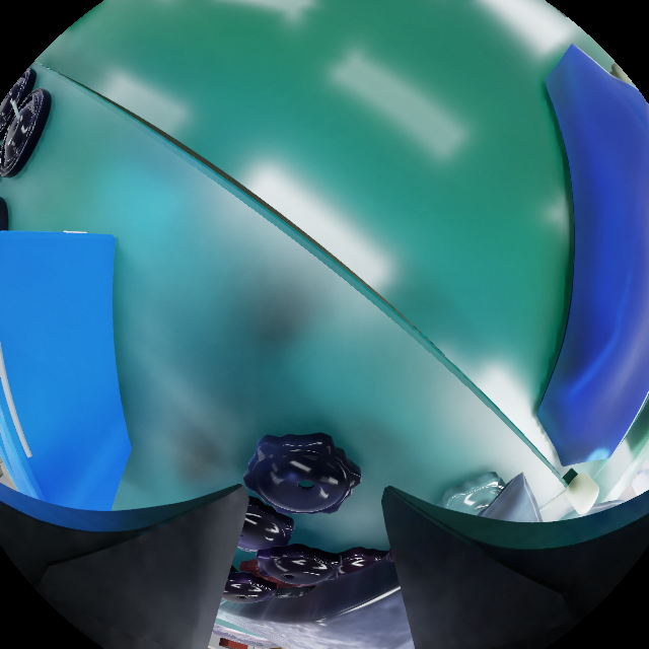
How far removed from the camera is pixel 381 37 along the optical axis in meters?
0.082

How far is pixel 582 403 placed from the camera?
10.8 cm

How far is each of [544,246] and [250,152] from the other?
153 mm

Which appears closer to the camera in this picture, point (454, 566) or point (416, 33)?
point (454, 566)

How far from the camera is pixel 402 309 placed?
114mm

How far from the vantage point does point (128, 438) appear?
10.0 cm

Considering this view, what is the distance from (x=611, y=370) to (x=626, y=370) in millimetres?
31

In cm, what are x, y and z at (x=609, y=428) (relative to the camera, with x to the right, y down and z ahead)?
(22.7, 8.3, 11.6)

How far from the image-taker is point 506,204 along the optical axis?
10.2cm

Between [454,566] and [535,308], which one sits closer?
[454,566]

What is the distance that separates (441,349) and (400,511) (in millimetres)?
74

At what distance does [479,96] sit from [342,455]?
185 millimetres

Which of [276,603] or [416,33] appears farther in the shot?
[276,603]

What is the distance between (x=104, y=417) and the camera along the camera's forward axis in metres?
0.083

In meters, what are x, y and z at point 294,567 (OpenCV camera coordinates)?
(-0.015, 0.119, 0.094)

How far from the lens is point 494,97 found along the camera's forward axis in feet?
0.290

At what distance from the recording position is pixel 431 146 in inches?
3.85
